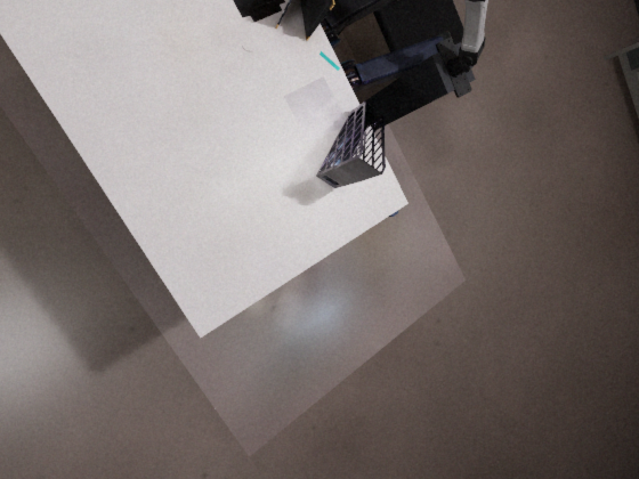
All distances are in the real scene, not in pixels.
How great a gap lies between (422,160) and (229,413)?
5.379ft

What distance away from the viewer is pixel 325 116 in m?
1.25

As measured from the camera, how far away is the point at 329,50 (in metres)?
1.26

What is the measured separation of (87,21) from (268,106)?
478 millimetres

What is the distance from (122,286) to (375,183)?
1.16m

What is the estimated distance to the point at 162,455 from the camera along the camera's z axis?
1.80 m

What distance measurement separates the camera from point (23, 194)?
1628 millimetres

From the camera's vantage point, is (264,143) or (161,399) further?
(161,399)

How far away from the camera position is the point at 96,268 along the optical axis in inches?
67.50

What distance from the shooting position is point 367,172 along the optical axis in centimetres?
101.8

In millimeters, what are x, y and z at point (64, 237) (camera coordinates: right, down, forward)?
(-1013, -7, 1676)

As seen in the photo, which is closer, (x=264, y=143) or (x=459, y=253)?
(x=264, y=143)

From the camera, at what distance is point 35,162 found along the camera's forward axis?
5.388ft

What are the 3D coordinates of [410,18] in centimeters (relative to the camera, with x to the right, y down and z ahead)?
(38.8, -93.6, 171.6)

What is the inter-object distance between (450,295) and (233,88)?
1.73m

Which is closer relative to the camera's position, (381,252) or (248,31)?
(248,31)

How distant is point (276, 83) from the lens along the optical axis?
3.934 ft

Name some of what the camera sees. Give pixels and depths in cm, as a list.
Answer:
- dark magazine file holder (342, 165): 105.6 cm
